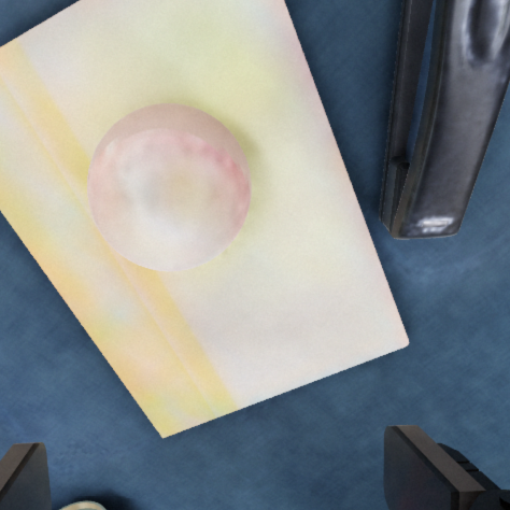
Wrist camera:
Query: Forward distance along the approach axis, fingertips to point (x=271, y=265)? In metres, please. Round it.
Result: 0.13 m
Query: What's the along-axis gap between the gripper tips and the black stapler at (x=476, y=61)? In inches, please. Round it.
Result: 2 in
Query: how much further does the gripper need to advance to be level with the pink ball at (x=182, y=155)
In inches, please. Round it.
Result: 2 in
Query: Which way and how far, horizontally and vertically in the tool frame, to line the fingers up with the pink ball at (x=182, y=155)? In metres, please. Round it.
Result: 0.01 m left and 0.08 m up
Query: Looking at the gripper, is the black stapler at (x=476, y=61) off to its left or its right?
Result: right
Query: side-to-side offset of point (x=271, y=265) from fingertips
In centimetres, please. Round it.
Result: 3 cm right
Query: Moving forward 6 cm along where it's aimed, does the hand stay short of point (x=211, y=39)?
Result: yep
